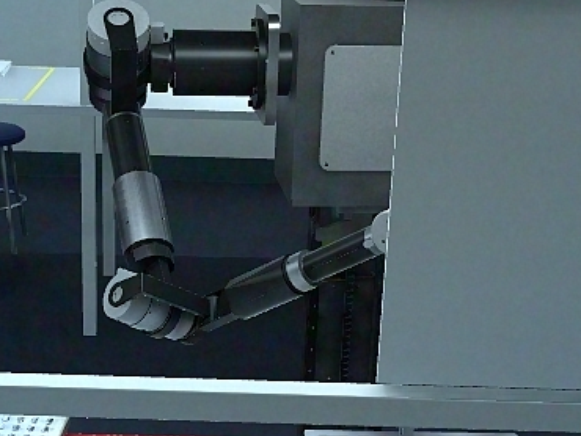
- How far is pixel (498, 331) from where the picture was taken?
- about 0.88 m
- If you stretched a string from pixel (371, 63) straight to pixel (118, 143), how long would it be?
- about 0.36 m
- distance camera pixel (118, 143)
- about 1.65 m
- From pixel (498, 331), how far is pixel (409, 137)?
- about 0.16 m
